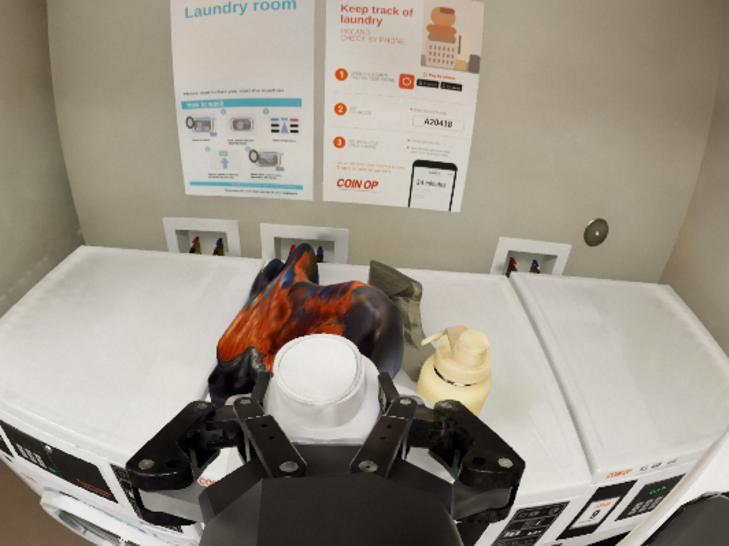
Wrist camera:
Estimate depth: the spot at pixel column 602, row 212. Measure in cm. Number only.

105.3

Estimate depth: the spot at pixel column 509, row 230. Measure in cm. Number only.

110.2

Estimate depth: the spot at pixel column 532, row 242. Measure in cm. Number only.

111.7

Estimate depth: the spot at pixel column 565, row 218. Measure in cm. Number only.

107.1

